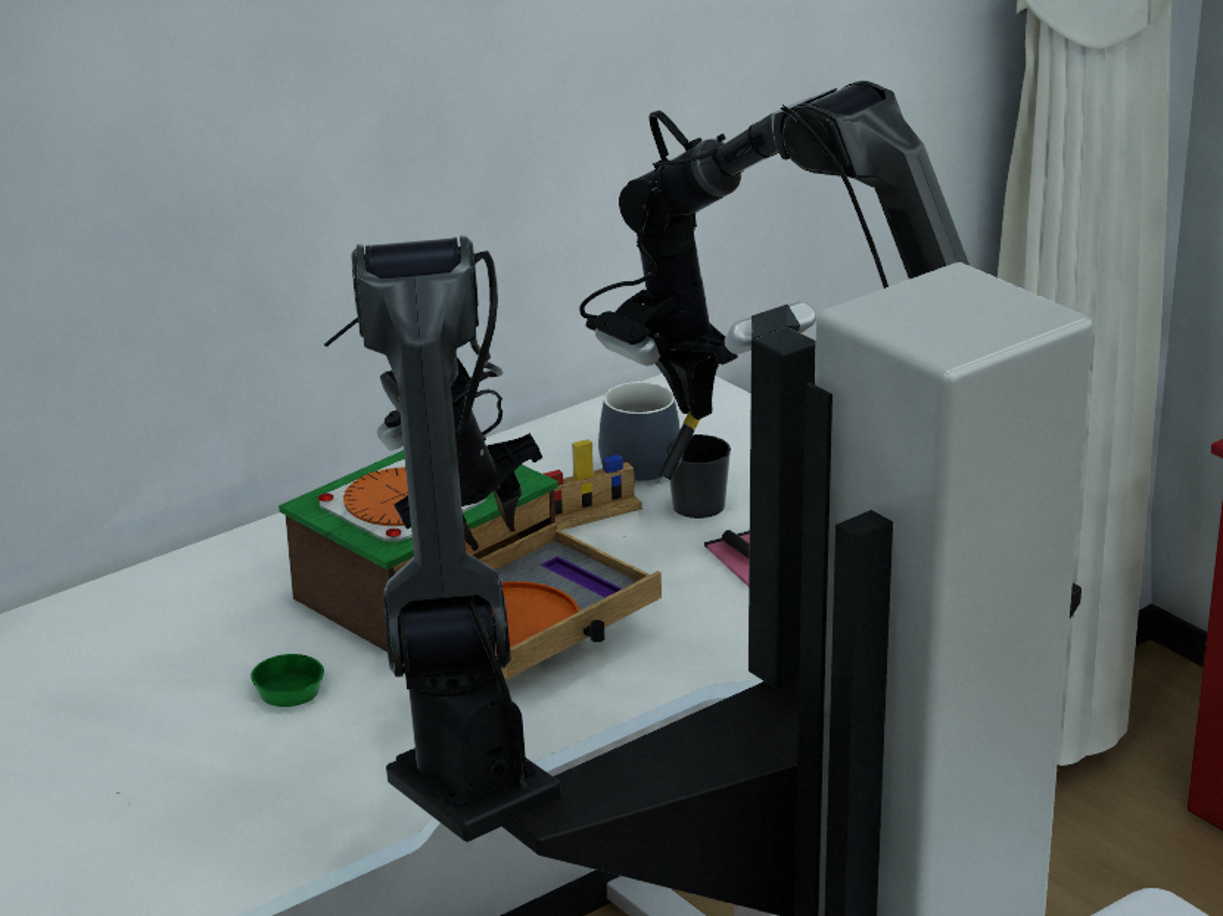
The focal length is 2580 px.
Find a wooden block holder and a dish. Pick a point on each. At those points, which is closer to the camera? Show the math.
Wooden block holder: pixel (596, 499), depth: about 280.8 cm
Dish: pixel (289, 670), depth: about 255.2 cm
Comparison: 255.2 < 280.8
Answer: dish
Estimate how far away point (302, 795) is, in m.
2.374
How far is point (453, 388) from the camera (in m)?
2.280
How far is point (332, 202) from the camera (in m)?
2.750
